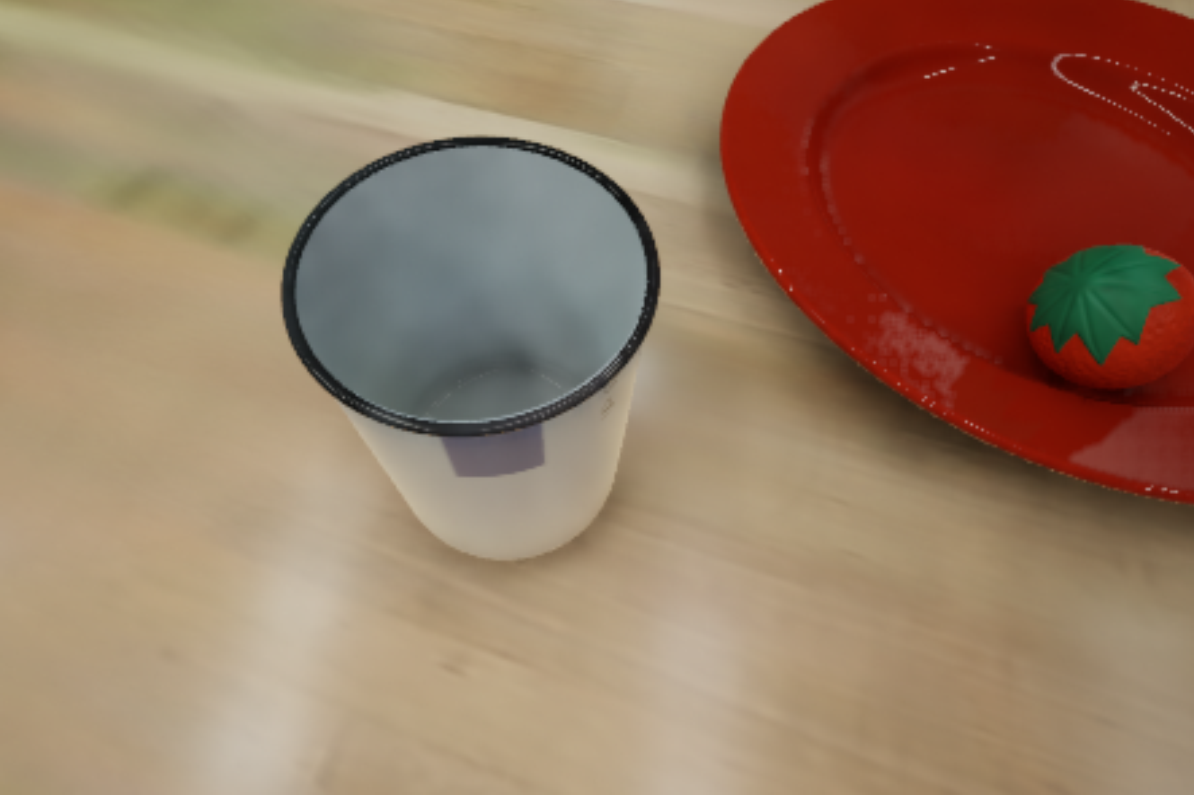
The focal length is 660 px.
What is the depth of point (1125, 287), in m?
0.191
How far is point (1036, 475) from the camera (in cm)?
20.7
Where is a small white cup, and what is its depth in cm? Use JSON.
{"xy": [491, 289], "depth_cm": 19.2}
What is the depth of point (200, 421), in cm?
21.8
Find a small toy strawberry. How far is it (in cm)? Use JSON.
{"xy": [1082, 319], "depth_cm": 19.7}
